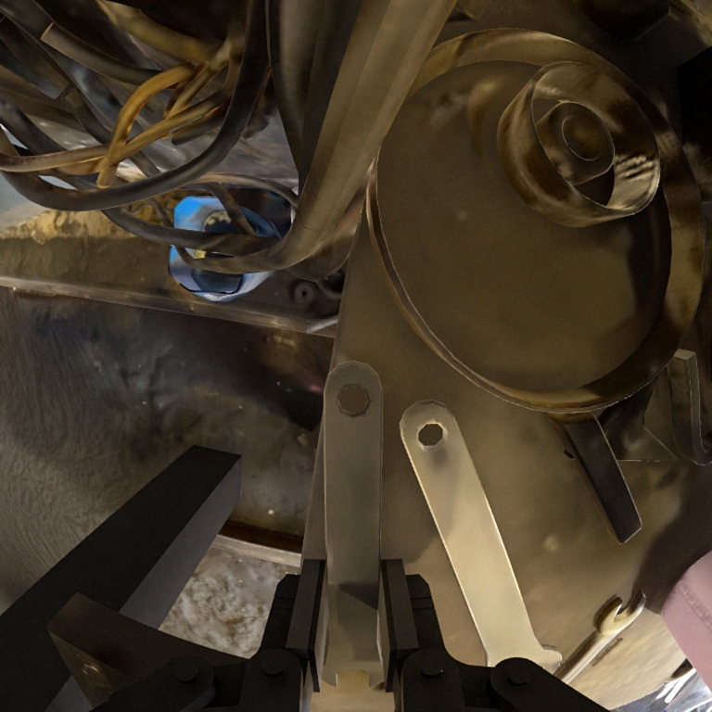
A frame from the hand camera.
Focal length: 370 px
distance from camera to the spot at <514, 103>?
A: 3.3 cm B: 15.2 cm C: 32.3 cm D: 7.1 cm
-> D
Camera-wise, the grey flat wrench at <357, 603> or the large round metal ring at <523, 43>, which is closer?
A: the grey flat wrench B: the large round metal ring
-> B
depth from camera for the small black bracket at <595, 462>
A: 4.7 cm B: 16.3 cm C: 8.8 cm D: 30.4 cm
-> C
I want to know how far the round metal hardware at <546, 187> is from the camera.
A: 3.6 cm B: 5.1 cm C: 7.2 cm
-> C
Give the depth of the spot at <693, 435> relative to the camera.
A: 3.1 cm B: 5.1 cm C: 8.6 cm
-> C
